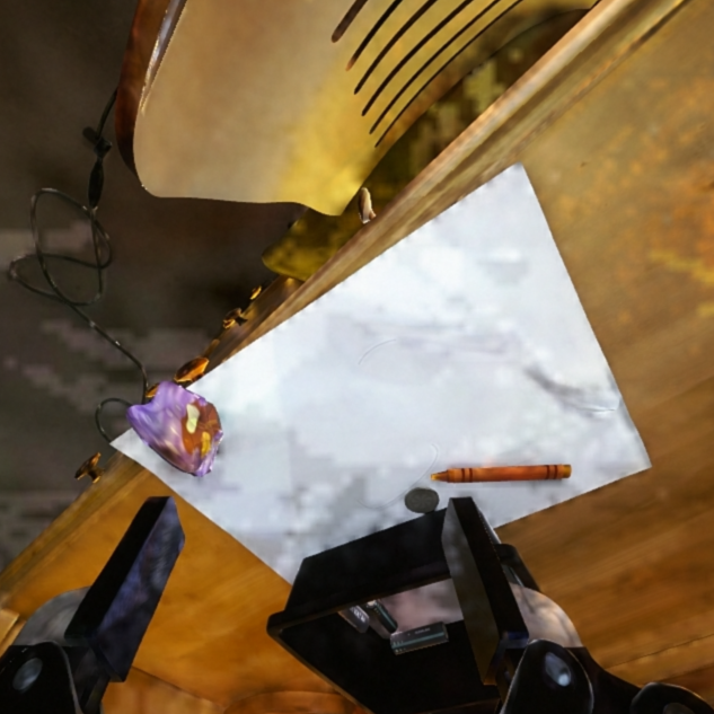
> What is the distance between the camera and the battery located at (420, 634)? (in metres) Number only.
0.310
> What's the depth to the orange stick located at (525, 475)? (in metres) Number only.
0.233
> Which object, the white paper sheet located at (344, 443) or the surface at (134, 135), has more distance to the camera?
white paper sheet located at (344, 443)
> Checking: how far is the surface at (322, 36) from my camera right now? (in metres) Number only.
0.162
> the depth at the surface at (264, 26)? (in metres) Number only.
0.134
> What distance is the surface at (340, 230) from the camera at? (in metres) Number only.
0.452
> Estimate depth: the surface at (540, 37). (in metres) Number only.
0.368
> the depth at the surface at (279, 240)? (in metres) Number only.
0.480
